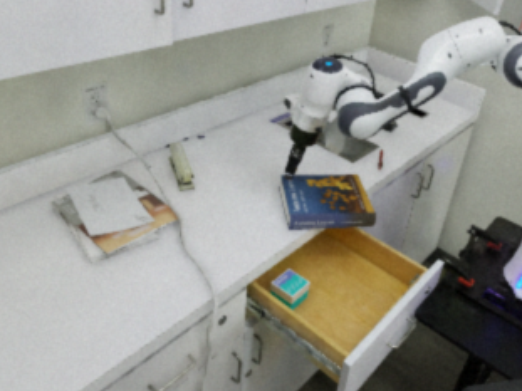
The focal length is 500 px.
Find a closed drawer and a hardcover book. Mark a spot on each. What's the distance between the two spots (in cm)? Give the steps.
Closed drawer: at (158, 366), depth ≈ 105.1 cm
Hardcover book: at (349, 200), depth ≈ 140.9 cm
Gap across the image ≈ 51.5 cm
Depth gap = 140.9 - 105.1 = 35.8 cm
Distance = sqrt(gap across the image^2 + depth gap^2) = sqrt(51.5^2 + 35.8^2) = 62.7 cm
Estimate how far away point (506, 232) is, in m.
1.643
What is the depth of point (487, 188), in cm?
225.0
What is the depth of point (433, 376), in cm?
200.8
